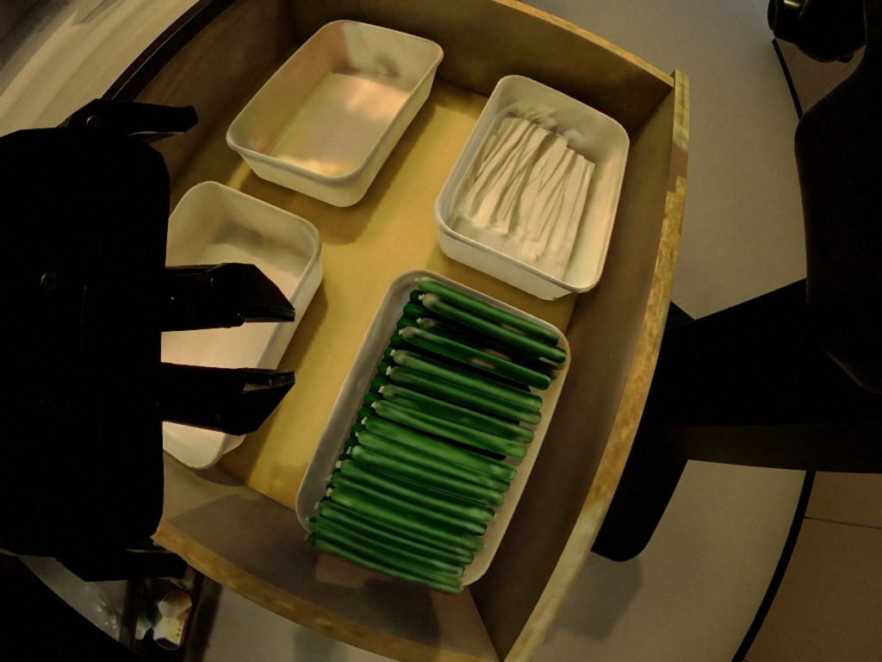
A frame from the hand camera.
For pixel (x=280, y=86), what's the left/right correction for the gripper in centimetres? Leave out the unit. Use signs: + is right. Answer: -11.6
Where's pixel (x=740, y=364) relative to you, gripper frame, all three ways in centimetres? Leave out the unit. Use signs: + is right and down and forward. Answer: [+36.7, +2.2, +20.0]
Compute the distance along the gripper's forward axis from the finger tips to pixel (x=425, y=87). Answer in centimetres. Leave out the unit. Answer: 20.4
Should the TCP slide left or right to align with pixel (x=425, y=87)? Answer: right
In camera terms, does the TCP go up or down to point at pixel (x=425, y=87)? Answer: up
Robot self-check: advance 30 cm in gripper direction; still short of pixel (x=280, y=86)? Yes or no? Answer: no
